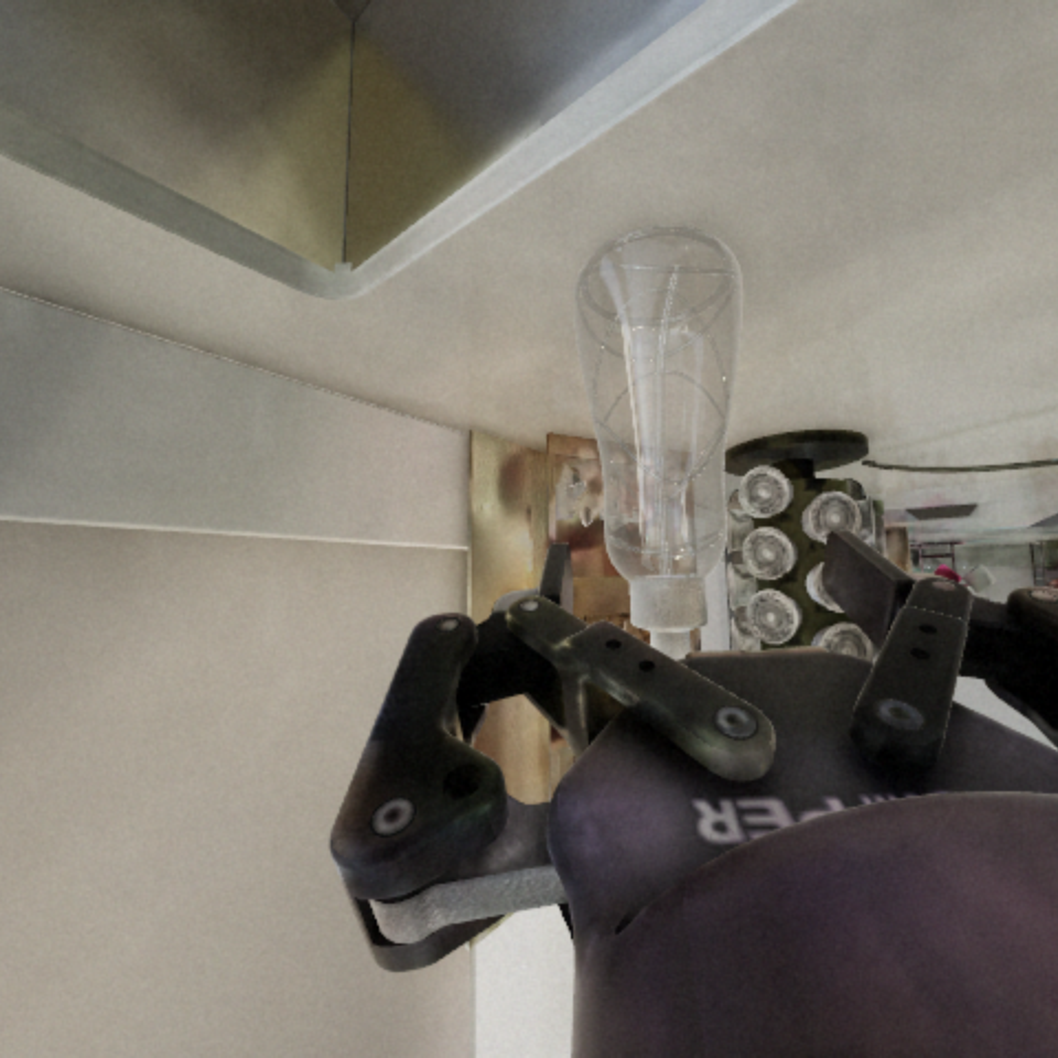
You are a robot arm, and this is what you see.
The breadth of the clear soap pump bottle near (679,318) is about 6 cm.
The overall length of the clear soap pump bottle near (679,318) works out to 13 cm.
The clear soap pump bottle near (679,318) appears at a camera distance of 17 cm.
